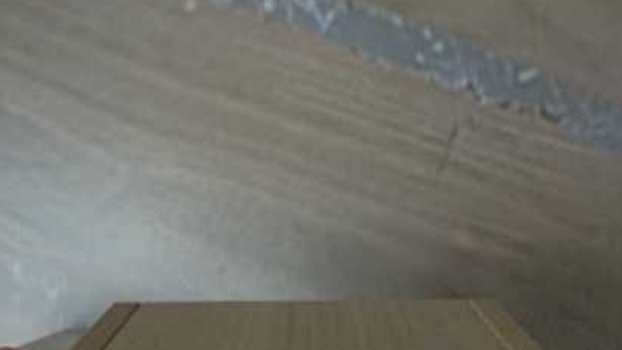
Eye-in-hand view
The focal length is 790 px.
The camera is separated from the point at (502, 256) by 29.1 centimeters.
The image puts the point at (515, 162) at a depth of 29.3 centimeters.
The distance from the camera to the point at (411, 269) comes out to 29.1 centimeters.
A string stretched from the point at (502, 256) to the point at (515, 162) would measure 3.5 centimeters.
The image puts the point at (486, 164) at a depth of 29.4 centimeters.
The point at (90, 40) appears at a camera distance of 29.8 centimeters.
Seen from the camera, the point at (612, 204) lies at a depth of 29.2 centimeters.
